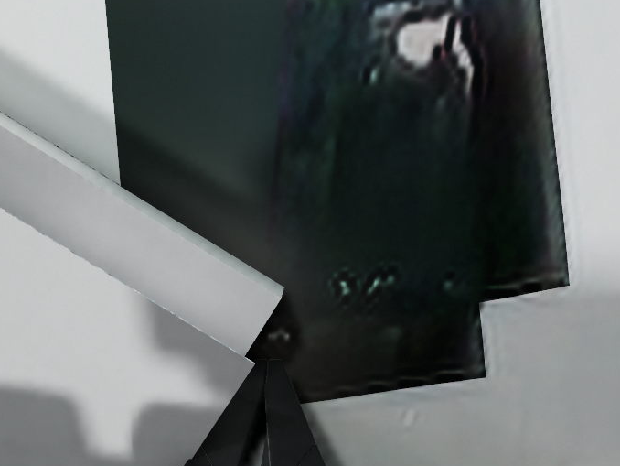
Taking depth into account, what's the distance between the spot at pixel column 307, row 426 and the spot at pixel column 67, row 23, in cm?
13.6 cm
What's the length of the vector from the spot at pixel column 568, row 81 to the spot at pixel column 465, row 31, in cm?
3.5 cm
From where this photo was taken, how far away is the spot at pixel column 160, row 130, in cm?
13.3 cm
Please compare the spot at pixel column 519, row 378 and the spot at pixel column 307, row 426 and say which is nearer to the camera.
The spot at pixel column 307, row 426
